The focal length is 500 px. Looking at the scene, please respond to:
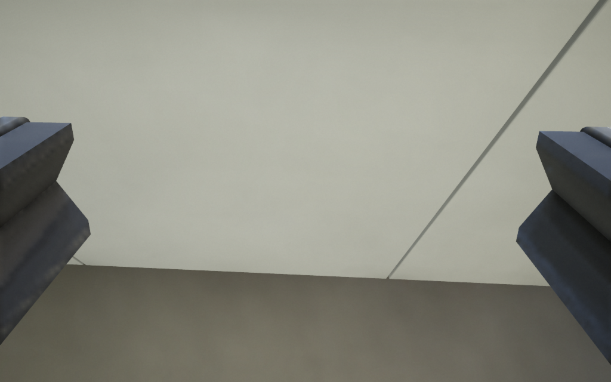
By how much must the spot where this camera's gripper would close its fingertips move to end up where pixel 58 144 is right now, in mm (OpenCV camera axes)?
(-40, 0, -23)

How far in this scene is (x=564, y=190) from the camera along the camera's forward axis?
0.08 meters

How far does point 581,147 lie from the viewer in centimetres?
7.8

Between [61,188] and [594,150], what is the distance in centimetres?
8.9

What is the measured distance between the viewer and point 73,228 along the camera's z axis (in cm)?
8.8

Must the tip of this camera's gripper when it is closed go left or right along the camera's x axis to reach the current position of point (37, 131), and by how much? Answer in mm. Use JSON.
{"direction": "left", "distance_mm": 43}

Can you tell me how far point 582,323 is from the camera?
0.235 feet

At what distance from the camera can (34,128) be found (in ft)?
0.27

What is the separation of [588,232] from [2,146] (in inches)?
3.50

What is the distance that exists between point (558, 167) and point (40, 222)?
3.29 inches

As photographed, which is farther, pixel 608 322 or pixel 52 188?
pixel 52 188

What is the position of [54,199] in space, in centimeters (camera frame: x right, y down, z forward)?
(-4.3, 0.2, 8.7)

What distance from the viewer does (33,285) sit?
2.93 inches

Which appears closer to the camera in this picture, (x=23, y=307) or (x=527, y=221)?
(x=23, y=307)

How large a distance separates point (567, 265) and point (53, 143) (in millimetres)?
83

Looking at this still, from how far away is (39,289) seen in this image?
7.6cm

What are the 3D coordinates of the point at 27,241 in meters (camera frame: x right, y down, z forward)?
(-0.043, 0.008, 0.077)

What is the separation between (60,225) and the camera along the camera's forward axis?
0.09m

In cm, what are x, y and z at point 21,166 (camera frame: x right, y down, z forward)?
(-4.0, -0.3, 7.1)

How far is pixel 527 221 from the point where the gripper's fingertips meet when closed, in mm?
44

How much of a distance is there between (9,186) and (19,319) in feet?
0.06

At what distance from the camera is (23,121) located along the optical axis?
3.34 inches
